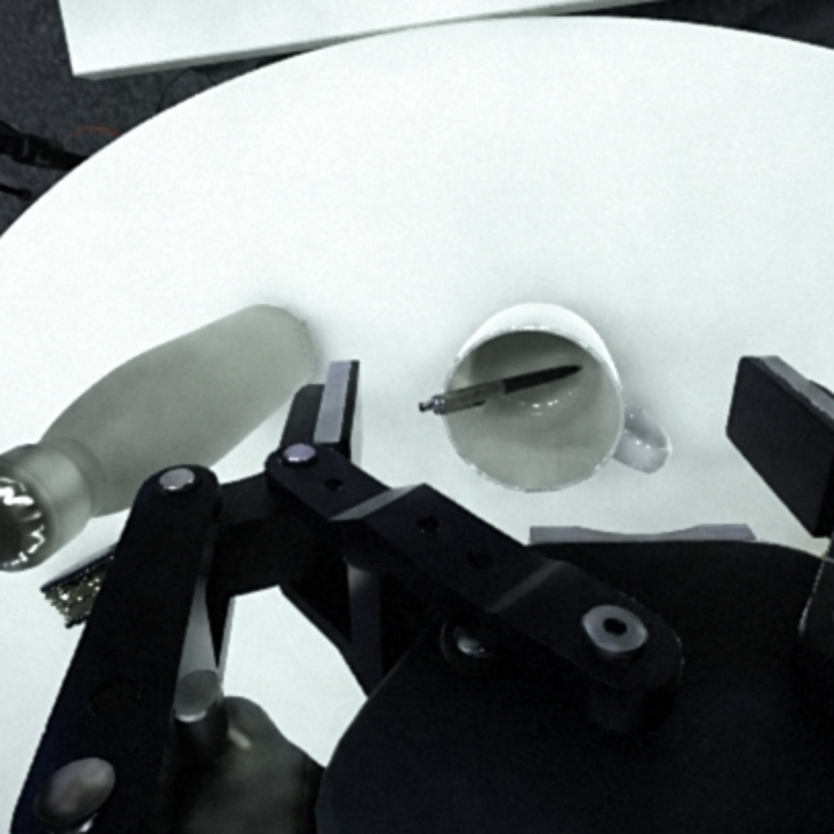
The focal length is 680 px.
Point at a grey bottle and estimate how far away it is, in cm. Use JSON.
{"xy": [185, 420], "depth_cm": 31.4}
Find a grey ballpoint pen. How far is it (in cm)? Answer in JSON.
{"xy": [528, 381], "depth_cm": 38.4}
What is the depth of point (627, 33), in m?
0.382
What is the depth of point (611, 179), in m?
0.403
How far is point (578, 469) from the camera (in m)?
0.360
